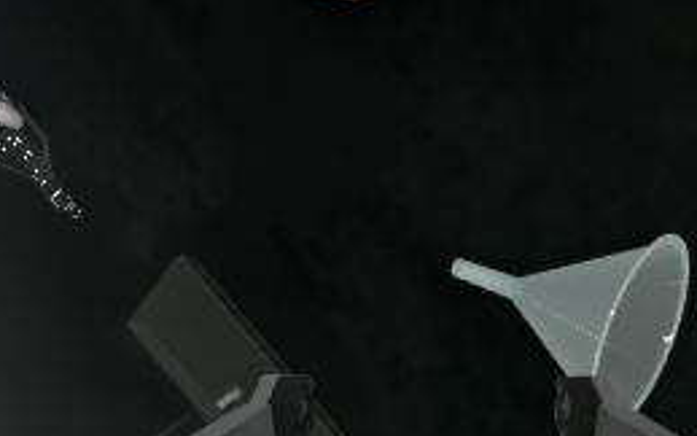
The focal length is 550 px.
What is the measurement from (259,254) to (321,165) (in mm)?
83

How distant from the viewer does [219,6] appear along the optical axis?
351 mm

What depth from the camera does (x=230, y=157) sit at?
0.38 m

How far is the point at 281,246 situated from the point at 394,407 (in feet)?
0.43

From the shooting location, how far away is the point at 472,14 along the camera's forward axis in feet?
0.89

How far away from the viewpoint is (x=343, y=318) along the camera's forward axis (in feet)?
1.18

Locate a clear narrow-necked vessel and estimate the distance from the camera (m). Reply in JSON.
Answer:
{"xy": [17, 135], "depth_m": 0.438}

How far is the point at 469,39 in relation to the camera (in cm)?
27.5

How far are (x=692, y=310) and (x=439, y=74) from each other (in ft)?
0.57

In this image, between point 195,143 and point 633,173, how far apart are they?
0.27 metres

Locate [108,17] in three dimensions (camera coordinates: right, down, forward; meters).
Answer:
(-0.147, -0.125, 0.399)

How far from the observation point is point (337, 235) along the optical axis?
1.134ft

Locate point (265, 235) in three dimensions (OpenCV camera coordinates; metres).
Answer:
(-0.051, 0.013, 0.376)

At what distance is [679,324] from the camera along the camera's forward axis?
0.815ft

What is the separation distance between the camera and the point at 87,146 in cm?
44.3

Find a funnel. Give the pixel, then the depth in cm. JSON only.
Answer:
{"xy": [604, 294], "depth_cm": 20.1}
